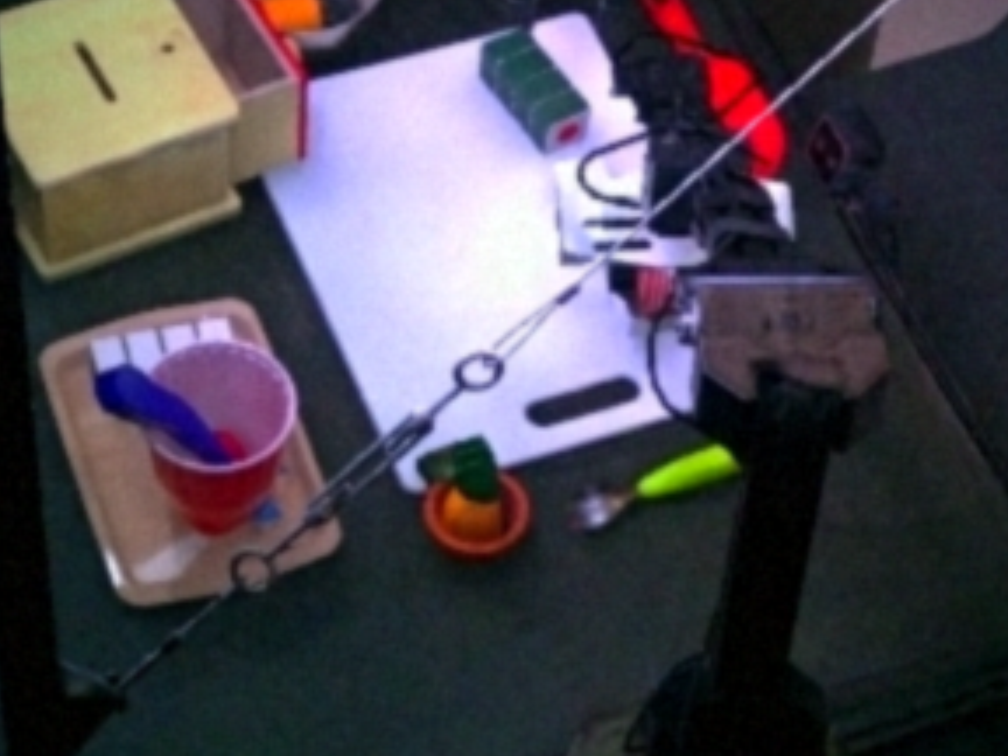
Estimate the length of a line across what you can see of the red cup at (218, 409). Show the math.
Physical size ≈ 13.0 cm
Edge pixels: (201, 535), (228, 339)
Size in the image = √((228 − 201)² + (535 − 339)²) = 198 px
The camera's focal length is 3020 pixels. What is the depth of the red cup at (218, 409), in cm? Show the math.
Depth = focal length × physical size / size in the image = 3020 × 13.0 / 198 = 198.3 cm
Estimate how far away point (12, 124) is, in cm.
200.6
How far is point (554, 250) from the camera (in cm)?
212.2
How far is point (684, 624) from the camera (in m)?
1.955
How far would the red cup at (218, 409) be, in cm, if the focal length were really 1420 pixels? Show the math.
Depth = focal length × physical size / size in the image = 1420 × 13.0 / 198 = 93.2 cm
